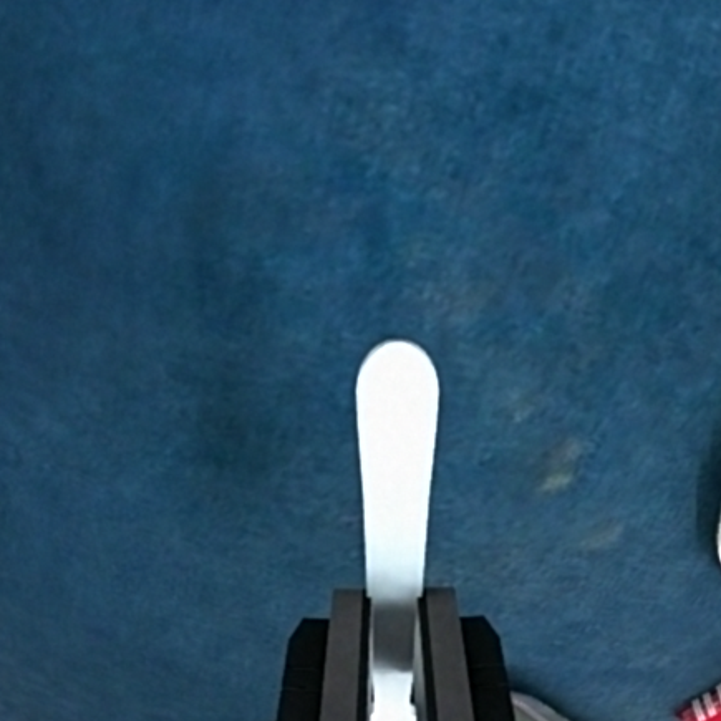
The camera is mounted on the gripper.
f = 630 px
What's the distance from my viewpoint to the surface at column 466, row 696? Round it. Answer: 8 cm
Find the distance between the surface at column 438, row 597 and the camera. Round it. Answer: 10 cm
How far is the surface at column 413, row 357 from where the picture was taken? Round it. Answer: 8 cm
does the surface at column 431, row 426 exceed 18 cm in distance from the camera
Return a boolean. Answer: false
